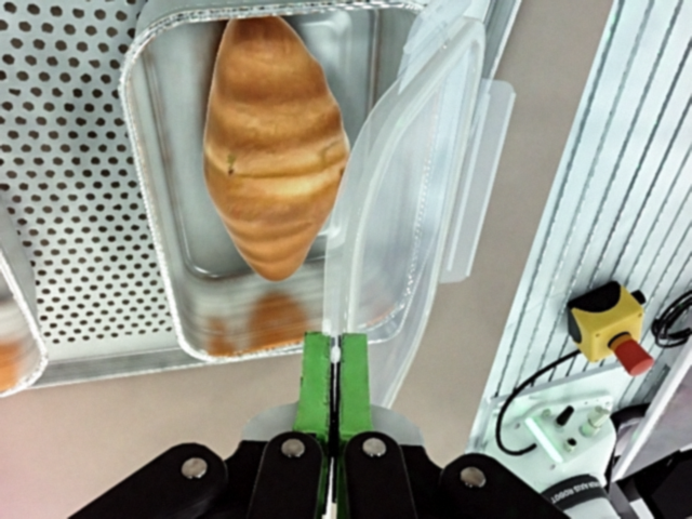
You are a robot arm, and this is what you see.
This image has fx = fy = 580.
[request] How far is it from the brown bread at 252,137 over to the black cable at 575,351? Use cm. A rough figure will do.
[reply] 70
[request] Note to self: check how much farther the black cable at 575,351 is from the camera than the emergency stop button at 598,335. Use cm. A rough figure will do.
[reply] 11
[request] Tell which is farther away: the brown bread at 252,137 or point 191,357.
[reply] point 191,357
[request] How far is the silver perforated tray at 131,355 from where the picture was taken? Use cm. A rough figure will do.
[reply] 37
